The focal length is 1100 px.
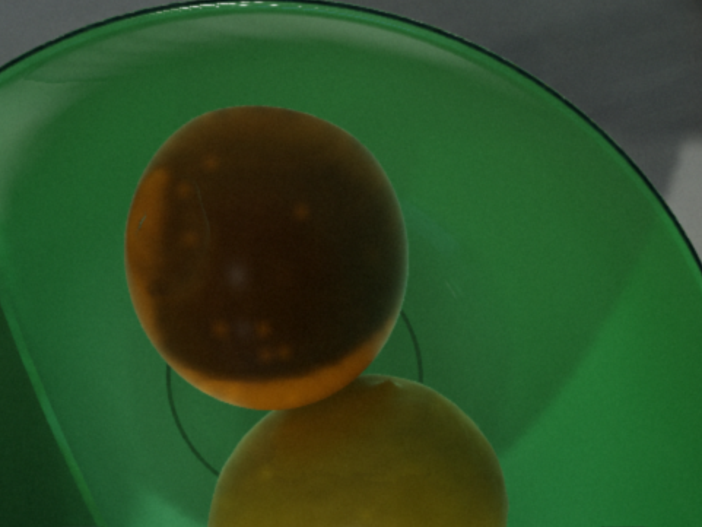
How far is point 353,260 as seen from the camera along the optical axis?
0.197 m

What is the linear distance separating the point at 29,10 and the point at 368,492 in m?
0.131

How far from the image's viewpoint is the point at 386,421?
0.681 ft

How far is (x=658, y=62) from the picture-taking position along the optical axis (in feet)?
0.798

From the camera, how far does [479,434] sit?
0.220 meters

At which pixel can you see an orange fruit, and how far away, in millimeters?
(243, 190), 191 millimeters

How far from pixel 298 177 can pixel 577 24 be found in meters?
0.084

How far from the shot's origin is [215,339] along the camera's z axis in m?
0.193

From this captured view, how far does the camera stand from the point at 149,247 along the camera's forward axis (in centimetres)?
20.1

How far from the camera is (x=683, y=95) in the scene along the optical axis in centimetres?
24.4

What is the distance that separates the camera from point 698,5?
9.51 inches

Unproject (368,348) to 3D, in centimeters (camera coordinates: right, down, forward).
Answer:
(0.3, 1.6, 20.6)

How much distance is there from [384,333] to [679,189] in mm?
82

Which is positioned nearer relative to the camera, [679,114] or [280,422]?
[280,422]

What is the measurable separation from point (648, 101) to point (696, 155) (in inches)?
0.63

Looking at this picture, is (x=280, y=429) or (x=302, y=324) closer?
(x=302, y=324)

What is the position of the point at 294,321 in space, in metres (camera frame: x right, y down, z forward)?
(-0.010, 0.010, 0.193)
